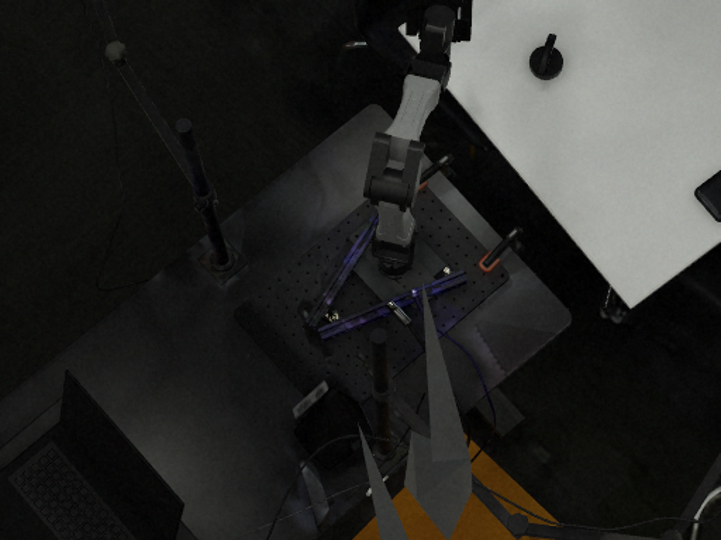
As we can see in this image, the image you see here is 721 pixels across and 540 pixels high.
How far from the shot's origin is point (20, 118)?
5.584 metres

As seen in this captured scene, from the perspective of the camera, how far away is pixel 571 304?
5.391 meters

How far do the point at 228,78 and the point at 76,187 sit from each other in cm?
44.6

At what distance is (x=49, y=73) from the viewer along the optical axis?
5.616 metres

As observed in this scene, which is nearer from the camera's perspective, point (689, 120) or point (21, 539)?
point (21, 539)

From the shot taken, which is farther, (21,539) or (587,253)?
(587,253)

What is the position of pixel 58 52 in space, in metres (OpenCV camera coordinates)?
(-0.723, -0.521, 5.632)

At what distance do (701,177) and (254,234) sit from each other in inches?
35.53

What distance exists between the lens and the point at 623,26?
4.813 metres

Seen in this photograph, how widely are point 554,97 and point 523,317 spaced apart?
501 millimetres

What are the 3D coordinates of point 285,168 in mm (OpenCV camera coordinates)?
(-177, -239, 5519)

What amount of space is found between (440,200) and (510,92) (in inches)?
12.54

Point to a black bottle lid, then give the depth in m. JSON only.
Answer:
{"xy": [547, 66], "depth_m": 4.729}

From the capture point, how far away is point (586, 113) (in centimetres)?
475.8

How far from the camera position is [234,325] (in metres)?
4.563

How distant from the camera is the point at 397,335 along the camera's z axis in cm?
453.2

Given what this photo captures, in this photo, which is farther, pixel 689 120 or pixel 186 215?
pixel 186 215

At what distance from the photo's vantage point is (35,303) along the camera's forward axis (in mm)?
5444
